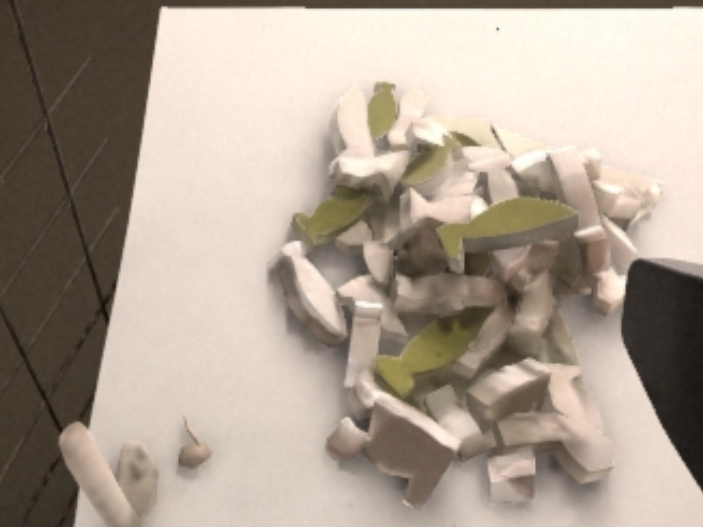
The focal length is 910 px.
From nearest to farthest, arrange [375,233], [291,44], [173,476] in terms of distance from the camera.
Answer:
[173,476] < [375,233] < [291,44]

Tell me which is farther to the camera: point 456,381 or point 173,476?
point 456,381

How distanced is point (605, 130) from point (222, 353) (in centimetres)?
25.0

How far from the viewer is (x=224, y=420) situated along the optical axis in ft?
1.34

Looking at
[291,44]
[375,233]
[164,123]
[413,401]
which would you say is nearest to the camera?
[413,401]

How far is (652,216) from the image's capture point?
1.606 feet

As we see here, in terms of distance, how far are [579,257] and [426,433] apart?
0.12 metres

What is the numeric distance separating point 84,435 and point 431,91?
30.9 cm

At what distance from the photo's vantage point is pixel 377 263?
0.45 m

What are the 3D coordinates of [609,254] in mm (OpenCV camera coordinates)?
(120, -4, 441)

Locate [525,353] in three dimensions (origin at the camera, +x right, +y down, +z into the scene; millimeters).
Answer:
(80, 42, 437)

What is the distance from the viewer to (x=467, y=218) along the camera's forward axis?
443 mm

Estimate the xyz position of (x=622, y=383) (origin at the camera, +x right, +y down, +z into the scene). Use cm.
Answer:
(12.4, 5.5, 43.6)

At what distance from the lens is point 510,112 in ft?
1.71

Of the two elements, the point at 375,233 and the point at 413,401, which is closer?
the point at 413,401

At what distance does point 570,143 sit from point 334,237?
0.485ft

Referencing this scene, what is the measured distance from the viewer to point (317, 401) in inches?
16.44

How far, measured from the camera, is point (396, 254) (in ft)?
1.52

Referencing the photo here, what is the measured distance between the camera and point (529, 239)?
42.5 centimetres

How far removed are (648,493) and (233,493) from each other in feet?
0.58

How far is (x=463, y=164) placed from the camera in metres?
0.46

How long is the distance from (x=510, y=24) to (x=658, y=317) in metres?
0.48

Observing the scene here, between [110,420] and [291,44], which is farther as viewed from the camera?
[291,44]
